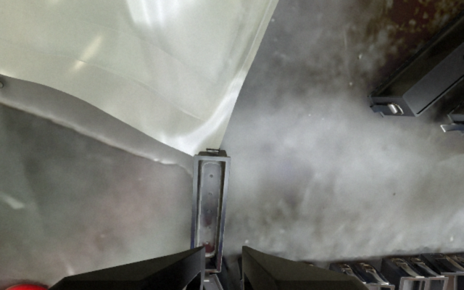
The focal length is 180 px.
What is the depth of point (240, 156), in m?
0.20
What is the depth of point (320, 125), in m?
0.20
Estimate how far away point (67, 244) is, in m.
0.22
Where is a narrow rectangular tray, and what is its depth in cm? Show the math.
Location: (395, 93)
Opposite edges: (413, 55), (447, 92)
Span in the image = √((447 - 413)² + (92 - 55)²) = 50 px
Physical span ≈ 4.9 cm
Distance = focal length × physical span / span in the image = 180 × 4.9 / 50 = 17.6 cm
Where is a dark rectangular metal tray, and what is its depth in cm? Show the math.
Location: (214, 202)
Opposite edges: (191, 213), (225, 215)
Span in the image = √((225 - 191)² + (215 - 213)²) = 34 px
Physical span ≈ 3.2 cm
Distance = focal length × physical span / span in the image = 180 × 3.2 / 34 = 16.9 cm
